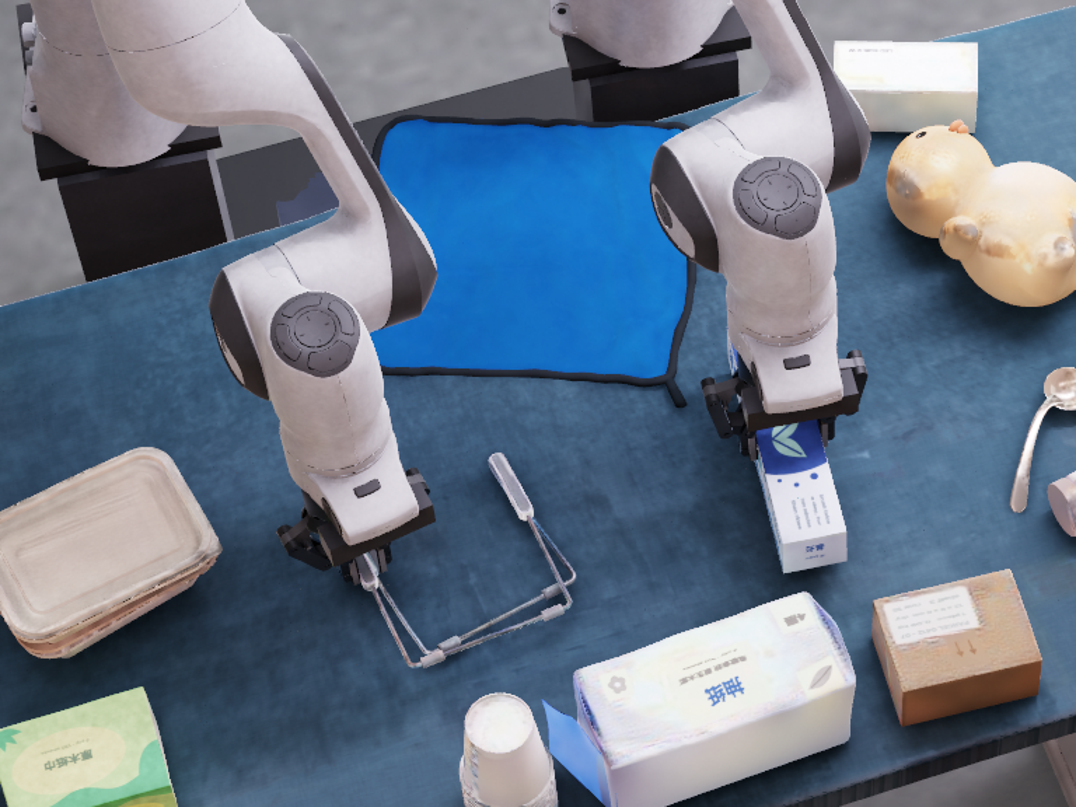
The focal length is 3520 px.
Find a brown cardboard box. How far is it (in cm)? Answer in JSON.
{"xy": [961, 622], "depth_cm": 285.0}
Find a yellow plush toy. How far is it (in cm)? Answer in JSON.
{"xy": [1034, 226], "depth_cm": 301.0}
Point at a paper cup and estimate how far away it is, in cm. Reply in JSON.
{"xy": [491, 751], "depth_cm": 272.7}
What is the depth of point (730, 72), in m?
3.286
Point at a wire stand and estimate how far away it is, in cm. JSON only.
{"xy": [520, 505], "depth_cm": 298.2}
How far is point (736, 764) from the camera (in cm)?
281.9
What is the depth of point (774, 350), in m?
2.788
